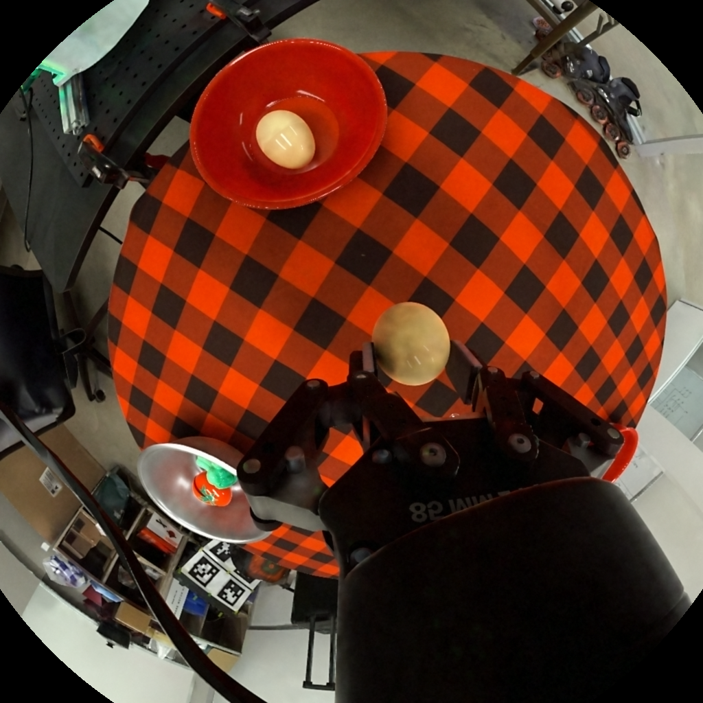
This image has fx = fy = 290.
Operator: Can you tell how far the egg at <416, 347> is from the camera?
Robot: Roughly 0.136 m from the viewpoint.
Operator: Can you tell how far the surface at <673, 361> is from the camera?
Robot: Roughly 0.796 m from the viewpoint.
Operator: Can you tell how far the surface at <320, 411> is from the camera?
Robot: Roughly 0.116 m from the viewpoint.
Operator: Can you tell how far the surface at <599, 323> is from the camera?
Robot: Roughly 0.284 m from the viewpoint.
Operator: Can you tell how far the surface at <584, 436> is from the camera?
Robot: Roughly 0.080 m from the viewpoint.
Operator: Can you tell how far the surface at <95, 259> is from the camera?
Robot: Roughly 0.948 m from the viewpoint.
